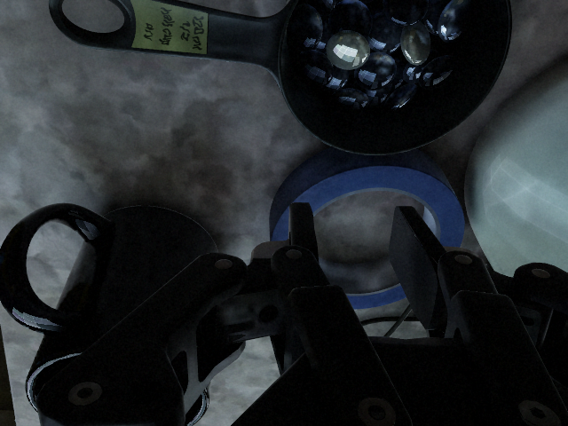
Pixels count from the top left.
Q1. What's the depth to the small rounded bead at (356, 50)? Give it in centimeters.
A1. 18.4 cm.

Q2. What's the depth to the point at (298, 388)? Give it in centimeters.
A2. 8.4 cm.

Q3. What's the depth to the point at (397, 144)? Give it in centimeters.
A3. 20.3 cm.

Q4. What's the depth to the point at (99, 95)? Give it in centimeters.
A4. 21.9 cm.

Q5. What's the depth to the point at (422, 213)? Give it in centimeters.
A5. 27.6 cm.

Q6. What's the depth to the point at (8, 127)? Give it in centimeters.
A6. 22.7 cm.

